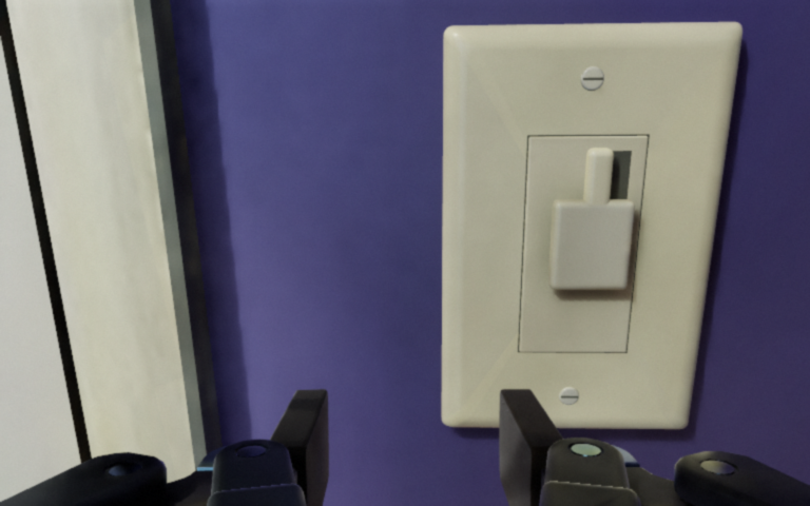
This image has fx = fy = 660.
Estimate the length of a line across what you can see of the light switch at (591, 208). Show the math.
Physical size ≈ 12.2 cm
Endpoints: (590, 427), (592, 24)
Size in the image = √((592 - 590)² + (427 - 24)²) = 403 px
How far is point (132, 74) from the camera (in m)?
0.17
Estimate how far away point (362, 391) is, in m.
0.22
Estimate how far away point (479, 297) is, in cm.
19.8
